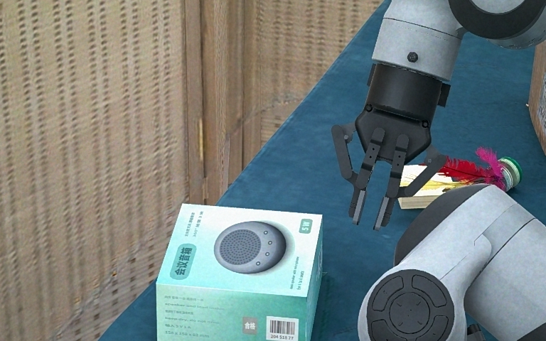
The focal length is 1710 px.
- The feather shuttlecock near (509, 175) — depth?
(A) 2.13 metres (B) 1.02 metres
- (A) 2.13 metres
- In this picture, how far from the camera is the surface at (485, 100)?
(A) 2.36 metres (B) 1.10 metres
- (A) 2.36 metres
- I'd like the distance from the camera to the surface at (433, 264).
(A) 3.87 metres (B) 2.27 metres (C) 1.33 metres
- (C) 1.33 metres
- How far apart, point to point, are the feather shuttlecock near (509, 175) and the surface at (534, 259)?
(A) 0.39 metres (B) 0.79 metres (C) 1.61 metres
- (B) 0.79 metres
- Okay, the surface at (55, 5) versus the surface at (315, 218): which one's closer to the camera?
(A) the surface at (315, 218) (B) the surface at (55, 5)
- (A) the surface at (315, 218)
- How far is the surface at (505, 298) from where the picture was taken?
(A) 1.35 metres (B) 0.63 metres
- (A) 1.35 metres
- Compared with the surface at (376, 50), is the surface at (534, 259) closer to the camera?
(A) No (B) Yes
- (B) Yes
